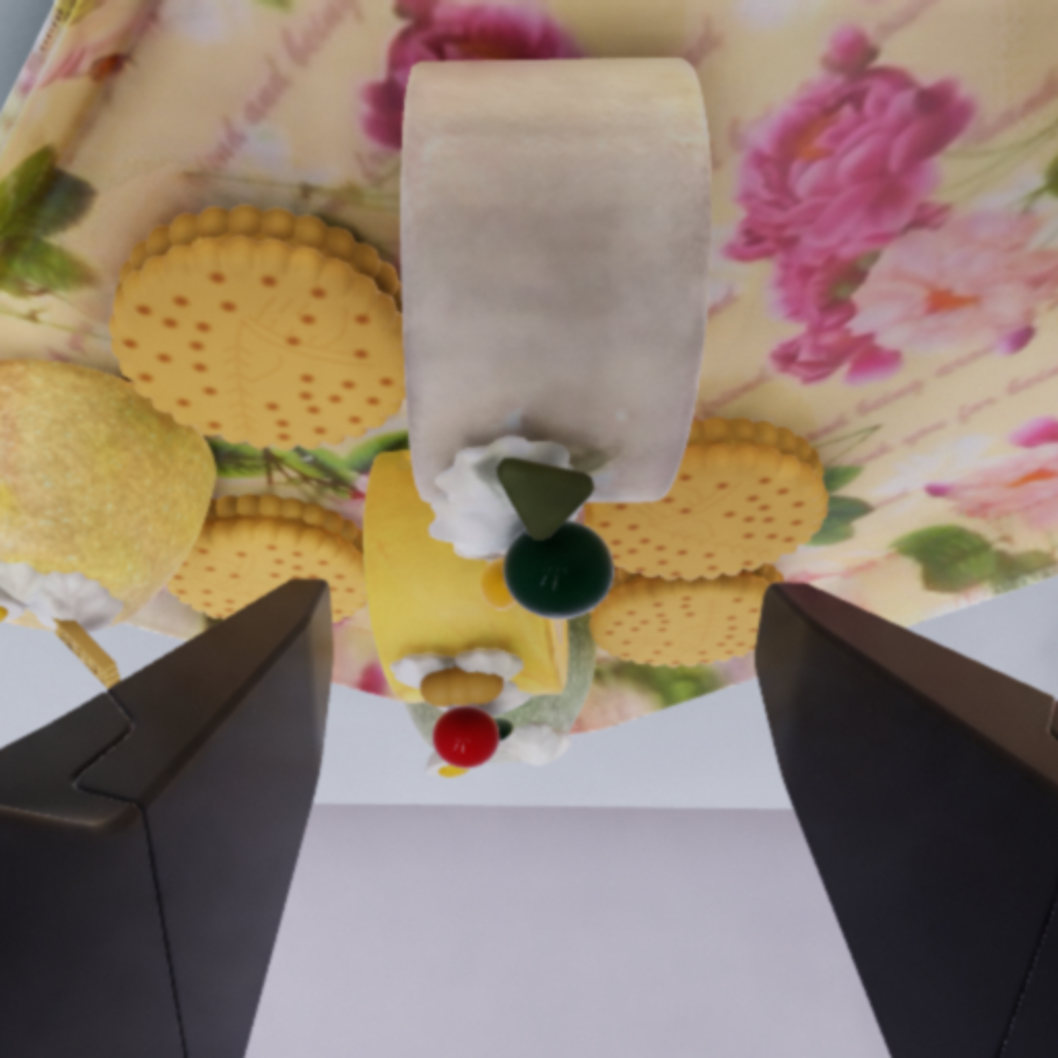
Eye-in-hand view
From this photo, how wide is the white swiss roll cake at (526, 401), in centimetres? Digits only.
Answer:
3.4
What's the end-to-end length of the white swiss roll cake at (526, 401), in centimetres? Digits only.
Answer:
6.5
